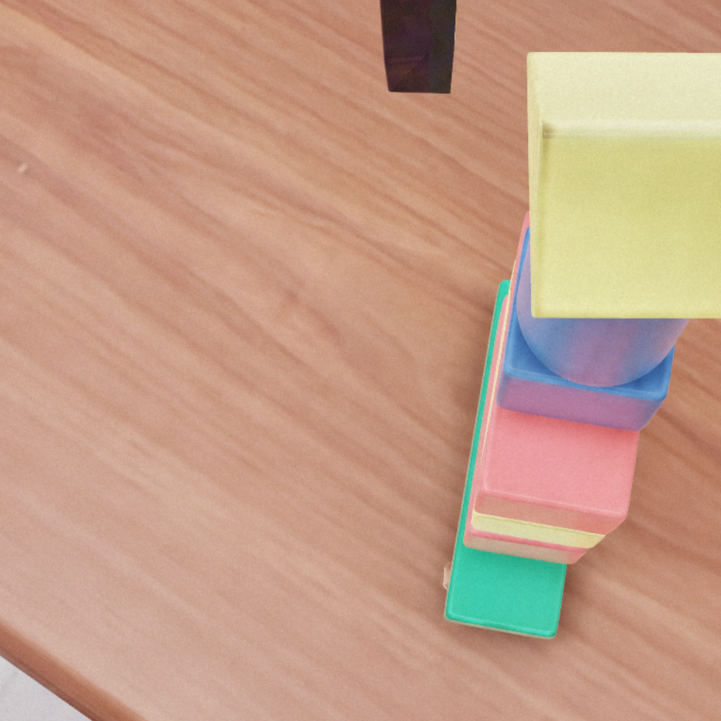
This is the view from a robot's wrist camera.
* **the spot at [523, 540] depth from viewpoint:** 33.6 cm
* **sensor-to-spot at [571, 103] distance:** 18.4 cm
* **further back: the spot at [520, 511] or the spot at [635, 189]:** the spot at [520, 511]
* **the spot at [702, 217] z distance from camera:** 18.3 cm
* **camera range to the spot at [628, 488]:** 27.8 cm
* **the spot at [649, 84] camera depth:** 18.9 cm
